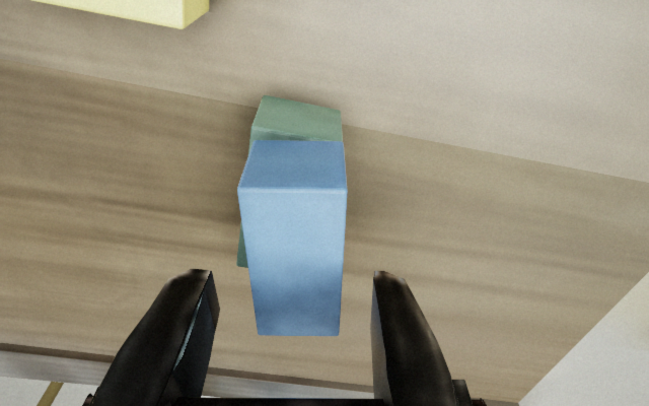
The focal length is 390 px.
> Is the blue rectangular block at (x=280, y=204) at a shallower depth than the green bridge block at (x=318, y=123)? Write 1 for yes and 0 for no.
1
> In this image, is the point at (x=464, y=255) over 300 mm away from the camera? Write 1 for yes and 0 for no.
0
> In this picture, how far from the camera is the point at (x=124, y=180) (millimeters)?
163 mm.
